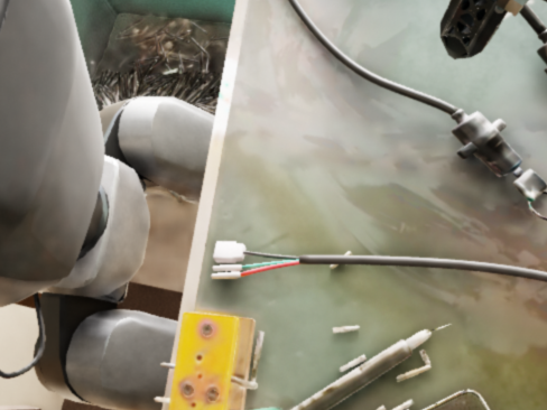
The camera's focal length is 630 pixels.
Give me the depth of pixel (427, 53). 47.9 centimetres
Is the dark grey cylindrical connector at (467, 130) nearer to the point the photo was taken from than pixel (169, 56)? Return a boolean. true
I want to know how far the yellow test fixture at (213, 366) is from the camera. 41.8 centimetres
Depth estimate for pixel (437, 66), please. 47.4 centimetres
